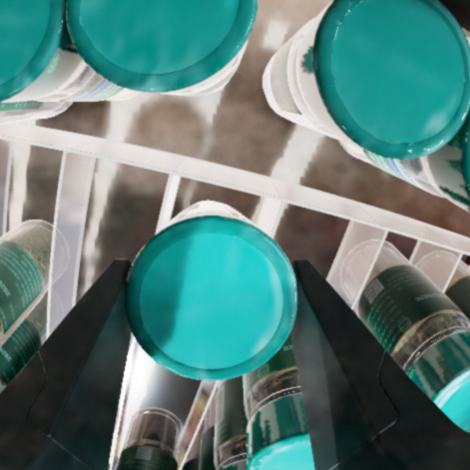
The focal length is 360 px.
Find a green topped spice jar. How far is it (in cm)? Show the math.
Position in the image: (243, 293)
Edges: (151, 238), (271, 358)
Apparent size = sqrt((271 - 151)^2 + (358 - 238)^2) = 170 px
Real size: about 4.1 cm
Distance from the camera = focal length * real size / apparent size = 360 * 4.1 / 170 = 8.7 cm
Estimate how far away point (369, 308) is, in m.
0.154
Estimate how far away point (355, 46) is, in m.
0.063
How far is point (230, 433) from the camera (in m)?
0.150
